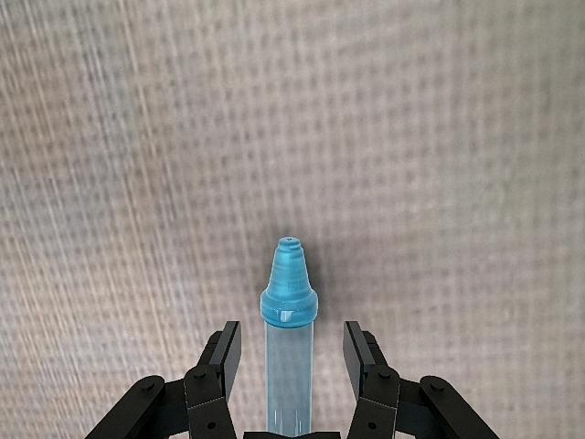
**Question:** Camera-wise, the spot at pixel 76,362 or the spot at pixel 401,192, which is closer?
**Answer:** Should be the spot at pixel 401,192.

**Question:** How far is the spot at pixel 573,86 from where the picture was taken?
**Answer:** Around 14.2 cm.

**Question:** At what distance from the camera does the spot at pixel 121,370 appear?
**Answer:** Roughly 21.2 cm.

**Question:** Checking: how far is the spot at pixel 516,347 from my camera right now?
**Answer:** 17.1 cm.

